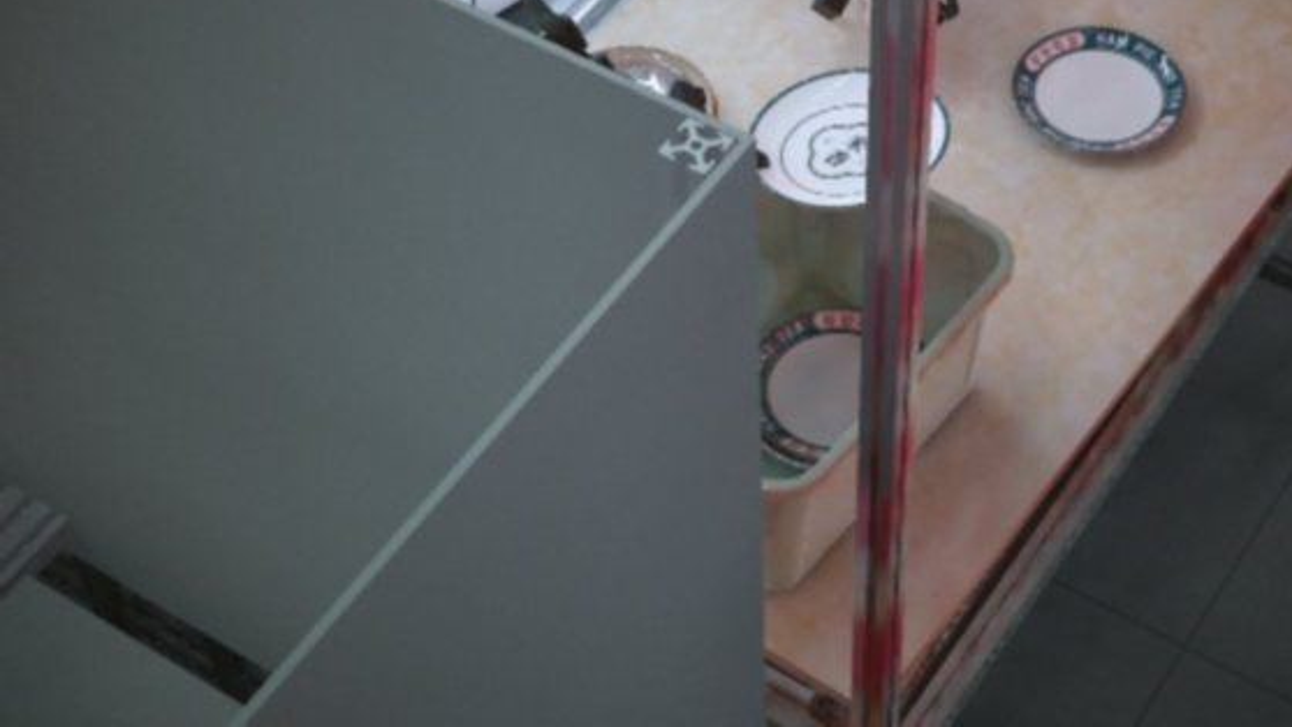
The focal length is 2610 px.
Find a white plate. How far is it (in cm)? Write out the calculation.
Pixel: (1121, 112)
Edges: (1012, 89), (1187, 89)
Apparent span = 1187 − 1012 = 175 px
Physical span ≈ 17.9 cm
Distance = focal length × physical span ÷ apparent span = 2610 × 17.9 ÷ 175 = 267.0 cm
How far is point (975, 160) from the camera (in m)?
2.634
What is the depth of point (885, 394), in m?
1.785
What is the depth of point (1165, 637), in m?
3.153
